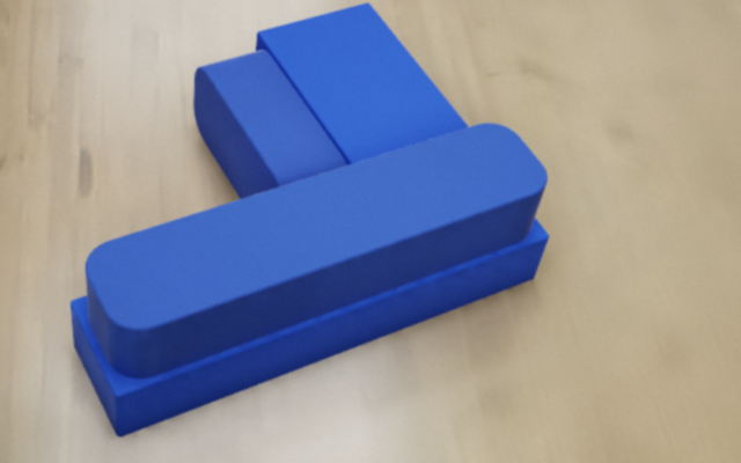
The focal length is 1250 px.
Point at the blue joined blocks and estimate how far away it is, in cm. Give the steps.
Position in the image: (440, 203)
Edges: (77, 353), (546, 173)
Span in the image = sqrt((546 - 77)^2 + (353 - 173)^2) = 502 px
Real span ≈ 12.9 cm
Distance = focal length * real span / span in the image = 1250 * 12.9 / 502 = 32.1 cm
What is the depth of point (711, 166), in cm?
40.1
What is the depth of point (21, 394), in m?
0.31
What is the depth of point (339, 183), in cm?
32.0
